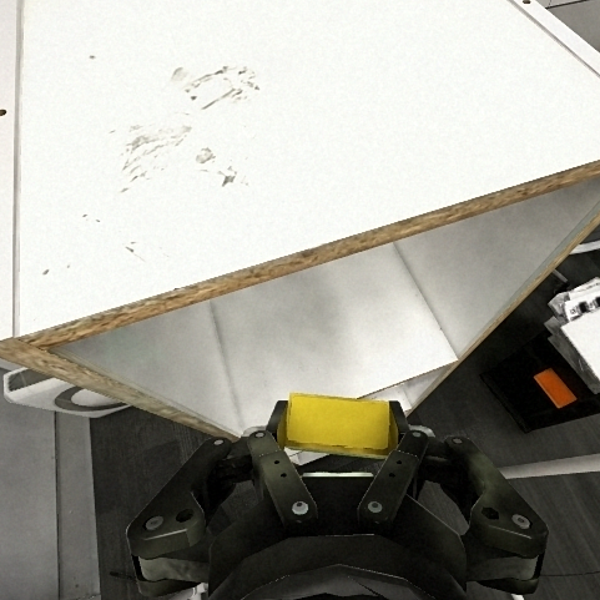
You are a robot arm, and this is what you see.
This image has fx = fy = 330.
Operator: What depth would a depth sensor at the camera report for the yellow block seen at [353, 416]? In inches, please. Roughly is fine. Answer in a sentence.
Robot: The yellow block seen at [353, 416] is at a depth of 7 in.
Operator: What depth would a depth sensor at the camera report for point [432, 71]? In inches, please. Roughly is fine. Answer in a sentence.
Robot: Point [432, 71] is at a depth of 7 in.
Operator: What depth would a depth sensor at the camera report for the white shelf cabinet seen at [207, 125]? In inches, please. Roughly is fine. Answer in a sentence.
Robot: The white shelf cabinet seen at [207, 125] is at a depth of 7 in.
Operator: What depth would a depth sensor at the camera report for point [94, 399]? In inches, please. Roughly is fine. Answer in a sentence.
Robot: Point [94, 399] is at a depth of 51 in.
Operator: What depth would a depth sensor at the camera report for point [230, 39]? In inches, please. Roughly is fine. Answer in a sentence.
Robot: Point [230, 39] is at a depth of 9 in.
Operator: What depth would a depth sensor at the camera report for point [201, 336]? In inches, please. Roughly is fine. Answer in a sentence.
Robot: Point [201, 336] is at a depth of 15 in.
